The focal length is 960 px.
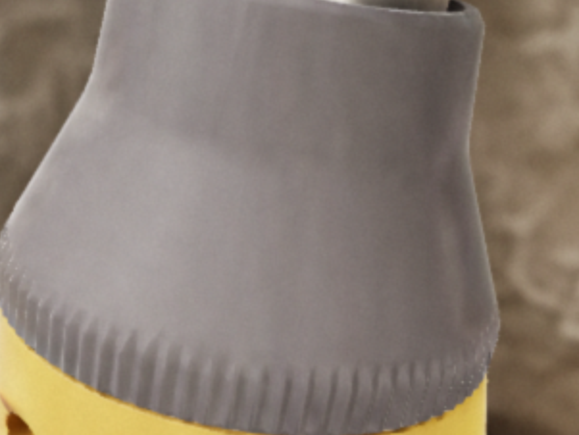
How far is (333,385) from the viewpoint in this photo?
0.292 feet

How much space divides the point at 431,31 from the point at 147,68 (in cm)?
2.7

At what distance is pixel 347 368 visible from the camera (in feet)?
0.29

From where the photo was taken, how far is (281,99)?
0.09 metres

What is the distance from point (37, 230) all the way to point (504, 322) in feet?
0.26

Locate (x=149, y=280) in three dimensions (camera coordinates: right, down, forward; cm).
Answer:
(-1.3, 0.6, 8.9)

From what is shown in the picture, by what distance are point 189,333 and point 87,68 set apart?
0.07 meters

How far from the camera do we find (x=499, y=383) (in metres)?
0.15

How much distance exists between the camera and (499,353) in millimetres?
148

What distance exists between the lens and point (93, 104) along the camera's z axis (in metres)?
0.10

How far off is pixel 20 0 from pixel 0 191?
2.9cm

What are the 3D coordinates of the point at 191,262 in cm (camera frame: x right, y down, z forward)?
(-0.9, 0.4, 8.8)

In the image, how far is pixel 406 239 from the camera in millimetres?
93

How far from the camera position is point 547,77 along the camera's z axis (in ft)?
0.44

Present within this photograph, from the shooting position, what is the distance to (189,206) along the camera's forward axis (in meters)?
0.09

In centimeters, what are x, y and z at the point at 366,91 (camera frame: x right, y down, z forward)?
(0.7, -1.2, 8.9)

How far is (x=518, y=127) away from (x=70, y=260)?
7.2 cm

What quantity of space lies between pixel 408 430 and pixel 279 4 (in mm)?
43
